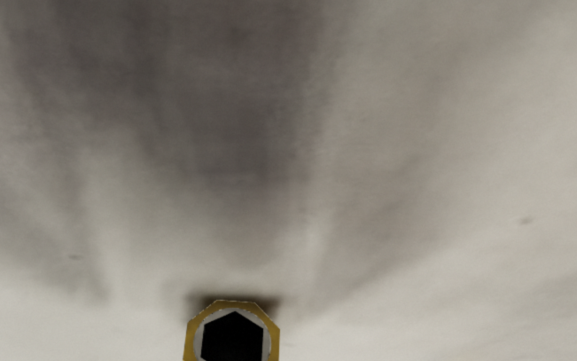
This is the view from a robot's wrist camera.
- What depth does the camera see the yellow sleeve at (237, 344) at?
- It's 155 mm away.
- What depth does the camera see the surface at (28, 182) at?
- It's 118 mm away.
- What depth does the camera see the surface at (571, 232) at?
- It's 125 mm away.
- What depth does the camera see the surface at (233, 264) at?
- It's 139 mm away.
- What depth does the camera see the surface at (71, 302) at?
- It's 155 mm away.
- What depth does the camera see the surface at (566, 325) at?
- It's 156 mm away.
